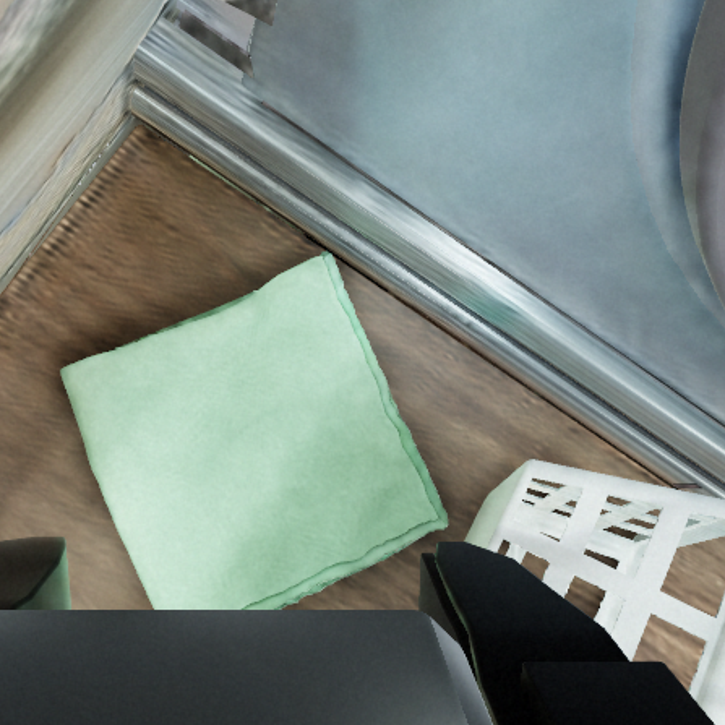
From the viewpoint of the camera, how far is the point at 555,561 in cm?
19.1

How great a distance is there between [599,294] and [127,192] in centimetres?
15.7

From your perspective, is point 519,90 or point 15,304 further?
point 15,304

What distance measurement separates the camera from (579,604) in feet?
0.875

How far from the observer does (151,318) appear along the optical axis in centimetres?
23.4

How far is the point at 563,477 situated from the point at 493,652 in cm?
13.2

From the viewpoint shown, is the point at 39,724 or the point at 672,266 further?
the point at 672,266

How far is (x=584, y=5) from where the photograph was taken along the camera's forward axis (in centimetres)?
14.4

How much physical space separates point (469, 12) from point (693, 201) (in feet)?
0.200

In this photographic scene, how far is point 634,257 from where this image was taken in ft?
0.659

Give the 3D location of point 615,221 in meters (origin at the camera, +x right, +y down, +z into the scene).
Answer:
(0.064, -0.036, 0.192)

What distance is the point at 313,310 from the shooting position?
249 millimetres

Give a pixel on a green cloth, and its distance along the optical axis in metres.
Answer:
(214, 492), 0.225 metres

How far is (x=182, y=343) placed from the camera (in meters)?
0.221

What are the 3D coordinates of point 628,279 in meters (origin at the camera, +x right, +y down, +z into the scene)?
(0.073, -0.023, 0.210)

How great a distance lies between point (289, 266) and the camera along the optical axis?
25.4 centimetres

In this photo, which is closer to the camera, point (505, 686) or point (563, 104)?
point (505, 686)

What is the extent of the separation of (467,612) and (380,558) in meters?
0.166
